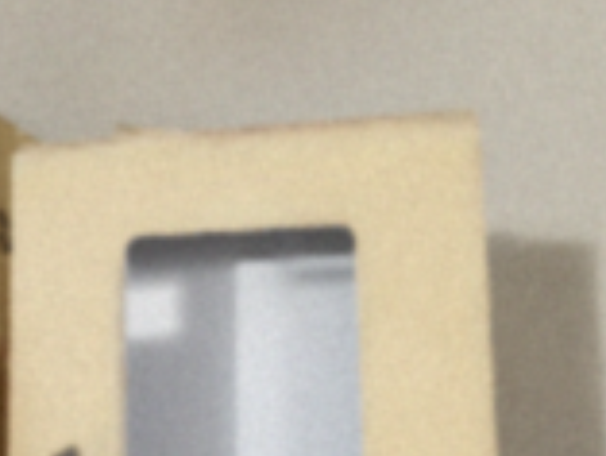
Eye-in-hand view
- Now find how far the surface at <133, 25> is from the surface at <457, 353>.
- Around 245mm, point to point.
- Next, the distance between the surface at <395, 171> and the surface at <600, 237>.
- I get 161mm.
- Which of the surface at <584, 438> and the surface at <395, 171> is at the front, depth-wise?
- The nearer one is the surface at <395, 171>.
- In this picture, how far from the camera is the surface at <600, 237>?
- 240mm or so.
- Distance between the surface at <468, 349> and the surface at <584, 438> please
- About 156mm.
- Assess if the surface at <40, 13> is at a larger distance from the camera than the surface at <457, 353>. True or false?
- true
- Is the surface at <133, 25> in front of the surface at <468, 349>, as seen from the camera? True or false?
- false
